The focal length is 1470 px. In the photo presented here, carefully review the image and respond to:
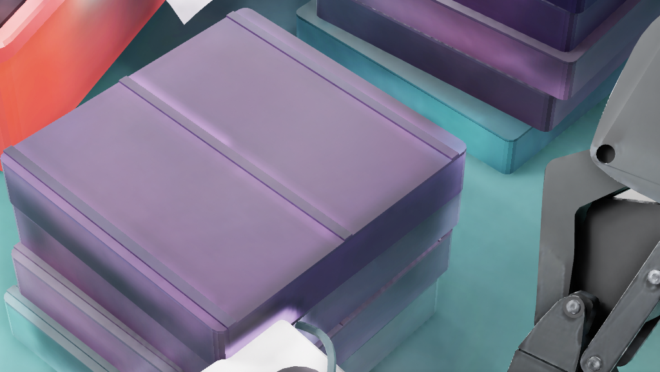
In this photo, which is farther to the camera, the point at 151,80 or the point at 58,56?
the point at 58,56

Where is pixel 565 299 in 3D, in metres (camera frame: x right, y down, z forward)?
(0.059, 0.028, 0.365)

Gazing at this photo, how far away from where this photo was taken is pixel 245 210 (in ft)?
1.753

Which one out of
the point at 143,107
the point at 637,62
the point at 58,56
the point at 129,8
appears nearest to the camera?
the point at 637,62

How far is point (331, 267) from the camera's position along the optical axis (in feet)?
1.726

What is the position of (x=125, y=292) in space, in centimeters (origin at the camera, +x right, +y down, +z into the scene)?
(-7.4, 3.9, 53.2)

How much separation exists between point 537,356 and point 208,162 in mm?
214

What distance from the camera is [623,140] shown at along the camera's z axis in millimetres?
344

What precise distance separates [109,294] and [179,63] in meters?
0.102

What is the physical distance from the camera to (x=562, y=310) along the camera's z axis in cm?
36.6

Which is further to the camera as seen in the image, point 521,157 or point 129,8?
point 129,8

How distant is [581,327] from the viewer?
0.364 m

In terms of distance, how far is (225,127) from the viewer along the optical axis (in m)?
0.566

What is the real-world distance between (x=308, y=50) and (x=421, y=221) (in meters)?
0.091

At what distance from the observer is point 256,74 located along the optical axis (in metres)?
0.589

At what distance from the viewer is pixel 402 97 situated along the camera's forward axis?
70.3cm

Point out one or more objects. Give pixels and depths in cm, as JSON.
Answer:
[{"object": "purple box", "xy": [197, 148], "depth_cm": 55.7}, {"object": "pinkish-purple slab", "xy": [573, 74], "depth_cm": 64.2}]
